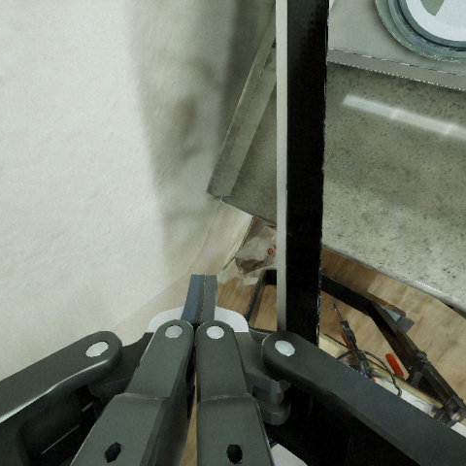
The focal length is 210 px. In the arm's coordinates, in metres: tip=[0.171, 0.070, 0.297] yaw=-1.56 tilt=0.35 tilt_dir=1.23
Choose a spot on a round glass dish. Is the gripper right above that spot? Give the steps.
Round glass dish: pixel (400, 37)
Where the gripper would land: (269, 219)
Error right in the picture ≈ 0.164 m
Error up in the picture ≈ 0.251 m
Picture right, in the arm's axes = (cos(yaw), sin(yaw)) = (cos(-1.56), sin(-1.56)) = (0.011, -1.000)
Picture up, in the arm's axes = (-sin(yaw), cos(yaw)) = (1.000, 0.011)
Move = error right * picture right + error up * picture up = 0.164 * (0.011, -1.000) + 0.251 * (1.000, 0.011) = (0.253, -0.161) m
Goal = tip + move = (0.171, 0.070) + (0.253, -0.161) = (0.424, -0.091) m
Length of the move = sqrt(0.253^2 + (-0.161)^2) = 0.300 m
Lined up (within 0.02 m)? 0.300 >= 0.02, so no
